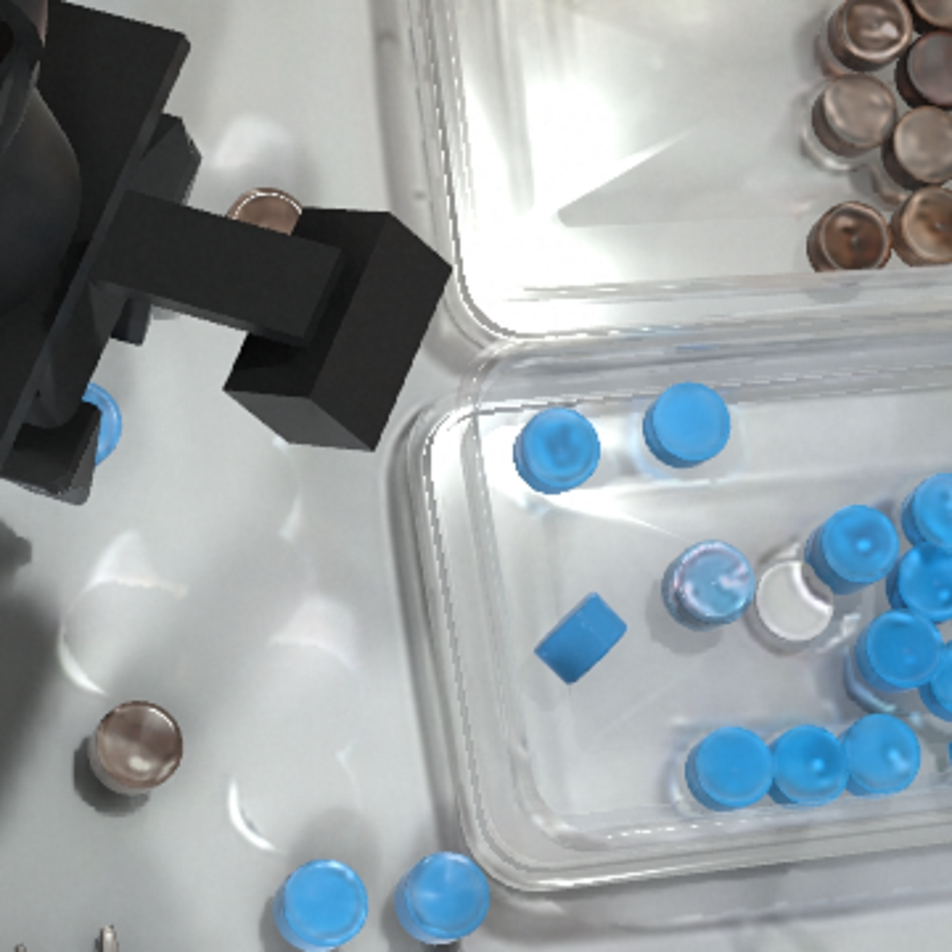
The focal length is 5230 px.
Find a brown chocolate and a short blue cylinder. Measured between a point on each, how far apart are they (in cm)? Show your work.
Brown chocolate: pixel (926, 72), depth: about 123.2 cm
Short blue cylinder: pixel (926, 583), depth: about 120.6 cm
Gap in the image plane: about 12.0 cm
Depth gap = 123.2 - 120.6 = 2.6 cm
Total distance = sqrt(gap in the image plane^2 + depth gap^2) = sqrt(12.0^2 + 2.6^2) = 12.3 cm
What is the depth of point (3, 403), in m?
1.05
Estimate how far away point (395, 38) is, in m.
1.22
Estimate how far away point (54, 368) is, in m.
1.06
